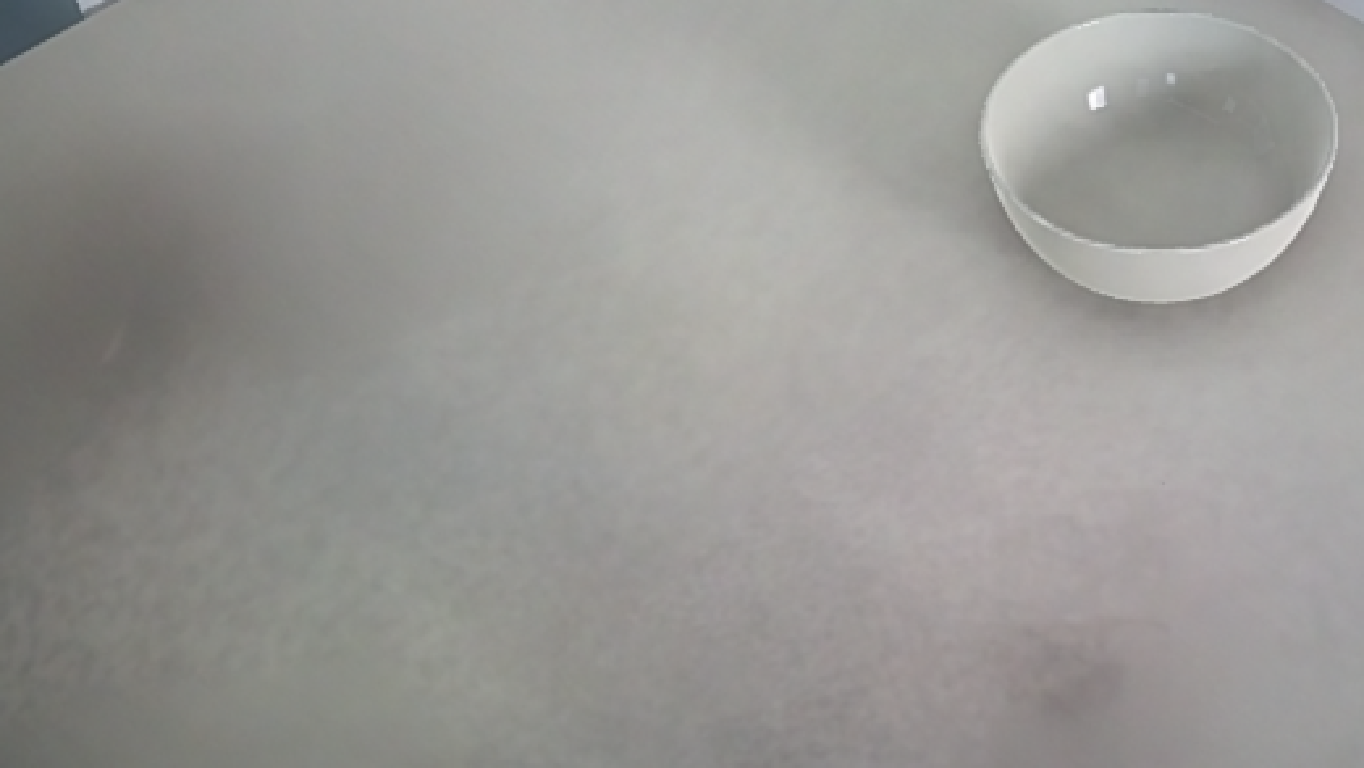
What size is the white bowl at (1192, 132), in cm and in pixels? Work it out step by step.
Real size ≈ 12.0 cm
Edge pixels: (984, 154), (1335, 154)
Size in pixels = 1335 − 984 = 351 px
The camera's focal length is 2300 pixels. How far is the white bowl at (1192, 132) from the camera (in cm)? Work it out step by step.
Distance = focal length × real size ÷ size in pixels = 2300 × 12.0 ÷ 351 = 78.6 cm
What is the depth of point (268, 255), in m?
0.834
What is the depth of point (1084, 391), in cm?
77.2
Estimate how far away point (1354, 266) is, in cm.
80.8
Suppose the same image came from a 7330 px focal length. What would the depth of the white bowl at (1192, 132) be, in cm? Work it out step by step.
Distance = focal length × real size ÷ size in pixels = 7330 × 12.0 ÷ 351 = 250.6 cm
